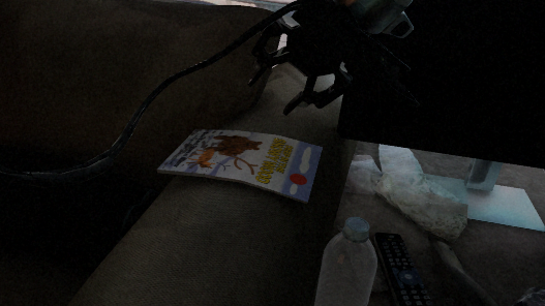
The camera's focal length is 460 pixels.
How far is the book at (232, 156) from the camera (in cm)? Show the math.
Actual span ≈ 22.6 cm
Endpoints: (179, 145), (315, 174)
Span in the image = sqrt((315 - 179)^2 + (174 - 145)^2) = 139 px
Distance = focal length * actual span / span in the image = 460 * 22.6 / 139 = 74.8 cm
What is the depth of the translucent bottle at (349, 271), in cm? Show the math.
Actual span ≈ 6.3 cm
Endpoints: (320, 267), (375, 276)
Span in the image = sqrt((375 - 320)^2 + (276 - 267)^2) = 56 px
Distance = focal length * actual span / span in the image = 460 * 6.3 / 56 = 51.8 cm
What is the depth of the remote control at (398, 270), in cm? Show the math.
Actual span ≈ 4.7 cm
Endpoints: (386, 275), (414, 264)
Span in the image = sqrt((414 - 386)^2 + (275 - 264)^2) = 30 px
Distance = focal length * actual span / span in the image = 460 * 4.7 / 30 = 72.1 cm
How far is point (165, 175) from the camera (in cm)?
96.1
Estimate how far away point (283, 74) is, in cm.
106.4
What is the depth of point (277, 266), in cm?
55.9
